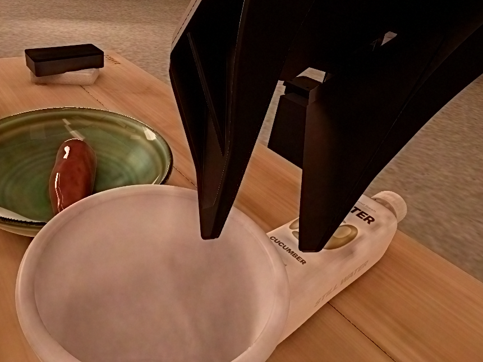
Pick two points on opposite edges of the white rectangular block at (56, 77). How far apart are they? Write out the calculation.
True span ≈ 10.9 cm
Opposite edges: (29, 77), (97, 77)
Apparent span = 97 − 29 = 68 px
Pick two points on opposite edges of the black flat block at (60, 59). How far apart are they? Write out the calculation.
True span ≈ 12.4 cm
Opposite edges: (26, 63), (103, 56)
Apparent span = √((103 − 26)² + (63 − 56)²) = 77 px
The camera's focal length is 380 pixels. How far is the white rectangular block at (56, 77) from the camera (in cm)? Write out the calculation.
Depth = focal length × true span ÷ apparent span = 380 × 10.9 ÷ 68 = 60.9 cm
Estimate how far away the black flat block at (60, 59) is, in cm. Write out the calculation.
Depth = focal length × true span ÷ apparent span = 380 × 12.4 ÷ 77 = 61.2 cm
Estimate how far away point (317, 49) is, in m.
0.155
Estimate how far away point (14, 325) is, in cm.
25.8
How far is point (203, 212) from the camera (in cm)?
14.7
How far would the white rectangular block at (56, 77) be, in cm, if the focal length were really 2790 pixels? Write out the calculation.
Depth = focal length × true span ÷ apparent span = 2790 × 10.9 ÷ 68 = 447.2 cm
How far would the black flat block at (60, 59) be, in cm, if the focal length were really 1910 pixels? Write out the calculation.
Depth = focal length × true span ÷ apparent span = 1910 × 12.4 ÷ 77 = 307.6 cm
